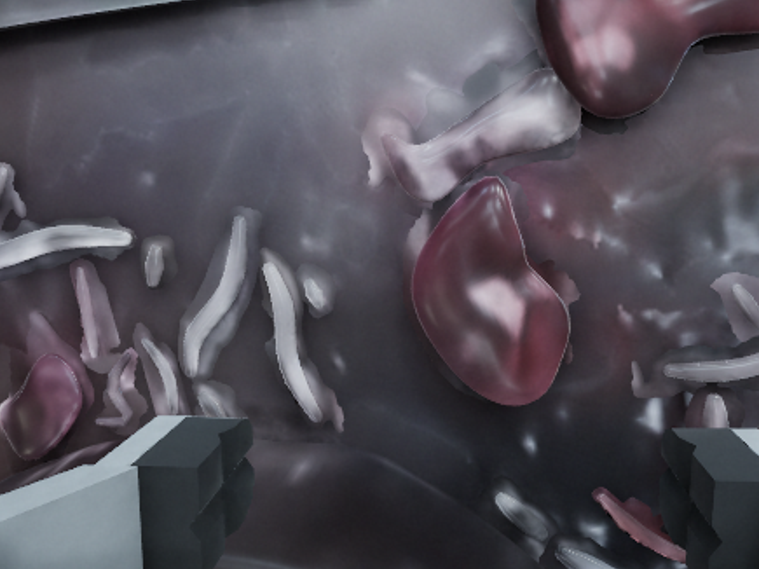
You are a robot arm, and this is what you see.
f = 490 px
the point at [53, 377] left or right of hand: left
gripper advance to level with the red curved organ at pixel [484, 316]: 7.5 cm
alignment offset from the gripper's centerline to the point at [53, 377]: 14.6 cm to the left, then 2.3 cm down
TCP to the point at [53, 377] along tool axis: 8.6 cm
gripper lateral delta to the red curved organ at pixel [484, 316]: 0.8 cm to the right
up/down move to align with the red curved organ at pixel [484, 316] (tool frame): 0.4 cm up
